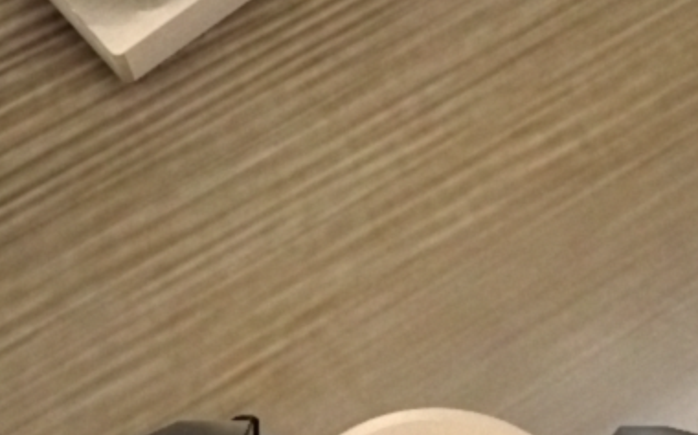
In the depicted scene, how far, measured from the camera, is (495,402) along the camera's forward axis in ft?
0.610

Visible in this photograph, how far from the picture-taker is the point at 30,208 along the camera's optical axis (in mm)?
206

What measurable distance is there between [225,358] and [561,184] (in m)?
0.064

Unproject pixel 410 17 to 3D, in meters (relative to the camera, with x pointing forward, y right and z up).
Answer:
(0.218, 0.011, 0.036)

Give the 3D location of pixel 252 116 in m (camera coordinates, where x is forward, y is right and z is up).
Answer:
(0.211, -0.017, 0.018)

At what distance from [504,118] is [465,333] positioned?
0.041 meters

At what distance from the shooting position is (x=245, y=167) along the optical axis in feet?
0.678

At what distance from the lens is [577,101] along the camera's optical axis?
20.9 centimetres

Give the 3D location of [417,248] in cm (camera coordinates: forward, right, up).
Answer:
(19.8, 1.2, -0.5)

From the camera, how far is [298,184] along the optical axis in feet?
0.672

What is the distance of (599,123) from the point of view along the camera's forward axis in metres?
0.207

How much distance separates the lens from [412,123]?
209 mm

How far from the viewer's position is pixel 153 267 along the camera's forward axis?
0.655ft

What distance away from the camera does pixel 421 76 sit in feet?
0.698

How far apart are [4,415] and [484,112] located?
0.095 meters

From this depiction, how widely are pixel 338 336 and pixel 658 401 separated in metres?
0.052
